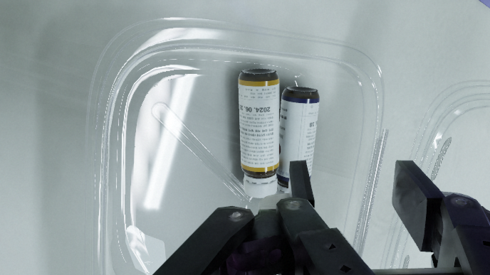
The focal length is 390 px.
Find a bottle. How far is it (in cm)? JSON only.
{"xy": [254, 114], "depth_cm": 22.5}
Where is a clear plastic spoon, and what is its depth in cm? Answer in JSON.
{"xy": [207, 160], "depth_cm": 24.2}
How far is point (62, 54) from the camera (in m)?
0.19
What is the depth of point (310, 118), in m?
0.24
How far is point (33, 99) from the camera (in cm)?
19.1
